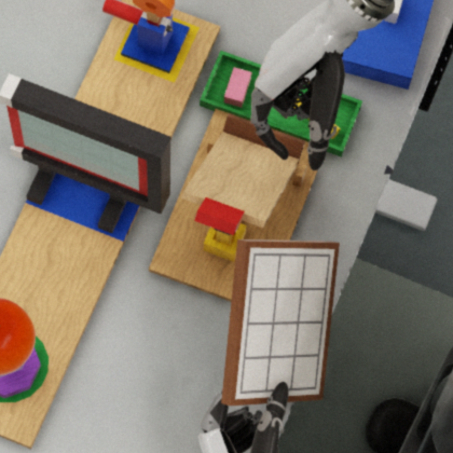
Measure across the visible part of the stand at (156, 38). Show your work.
Real size ≈ 5.6 cm
Opposite edges: (132, 28), (180, 49)
Size in pixels = √((180 − 132)² + (49 − 28)²) = 52 px
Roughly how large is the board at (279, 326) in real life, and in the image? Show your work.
Real size ≈ 13.9 cm
Opposite edges: (273, 390), (288, 240)
Size in pixels = √((288 − 273)² + (390 − 240)²) = 151 px
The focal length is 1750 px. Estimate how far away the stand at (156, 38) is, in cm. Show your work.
Depth = focal length × real size ÷ size in pixels = 1750 × 5.6 ÷ 52 = 188.5 cm
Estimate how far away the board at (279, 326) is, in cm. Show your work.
Depth = focal length × real size ÷ size in pixels = 1750 × 13.9 ÷ 151 = 161.1 cm
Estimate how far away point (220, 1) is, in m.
1.885
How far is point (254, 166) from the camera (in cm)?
175.5
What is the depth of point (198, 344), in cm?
177.4
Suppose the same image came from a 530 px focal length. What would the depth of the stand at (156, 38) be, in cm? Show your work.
Depth = focal length × real size ÷ size in pixels = 530 × 5.6 ÷ 52 = 57.1 cm
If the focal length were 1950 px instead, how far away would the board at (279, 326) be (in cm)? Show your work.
Depth = focal length × real size ÷ size in pixels = 1950 × 13.9 ÷ 151 = 179.5 cm
